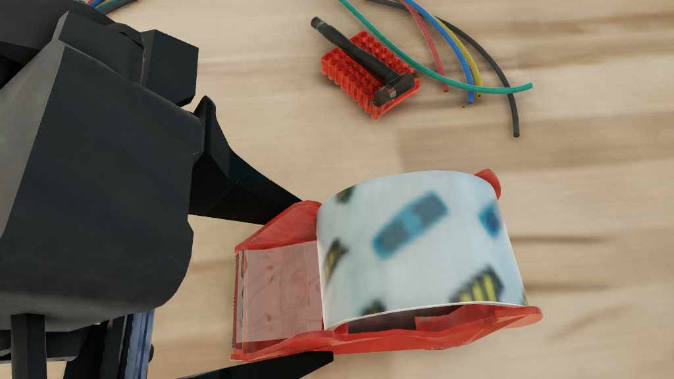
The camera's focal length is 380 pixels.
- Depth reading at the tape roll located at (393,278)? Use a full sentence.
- Looking through the camera, the tape roll located at (393,278) is about 5.1 in away.
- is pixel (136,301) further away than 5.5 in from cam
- No.
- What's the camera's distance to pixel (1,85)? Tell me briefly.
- The picture puts pixel (1,85) at a depth of 3.3 in.
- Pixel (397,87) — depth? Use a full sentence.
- From where the picture was taken, pixel (397,87) is about 10.6 in away.
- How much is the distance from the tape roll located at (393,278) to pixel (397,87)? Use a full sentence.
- The Euclidean distance from the tape roll located at (393,278) to pixel (397,87) measures 7.0 in.
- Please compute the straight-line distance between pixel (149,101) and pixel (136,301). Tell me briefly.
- As the crow flies, pixel (149,101) to pixel (136,301) is 1.6 in.
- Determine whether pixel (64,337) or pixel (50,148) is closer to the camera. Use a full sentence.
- Looking at pixel (64,337) and pixel (50,148), the camera sits closer to pixel (50,148).
